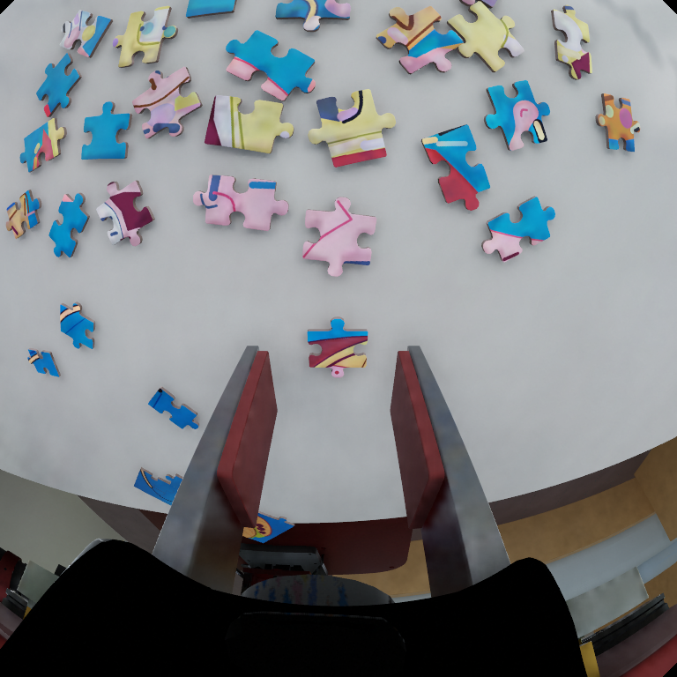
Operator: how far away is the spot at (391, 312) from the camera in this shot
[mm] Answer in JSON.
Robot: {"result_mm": 105}
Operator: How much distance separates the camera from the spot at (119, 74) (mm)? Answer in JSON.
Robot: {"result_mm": 60}
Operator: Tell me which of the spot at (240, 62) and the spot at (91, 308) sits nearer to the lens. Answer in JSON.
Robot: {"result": "spot at (240, 62)"}
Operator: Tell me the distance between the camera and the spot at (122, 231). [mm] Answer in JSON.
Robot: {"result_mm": 87}
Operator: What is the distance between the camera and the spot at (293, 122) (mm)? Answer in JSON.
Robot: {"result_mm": 75}
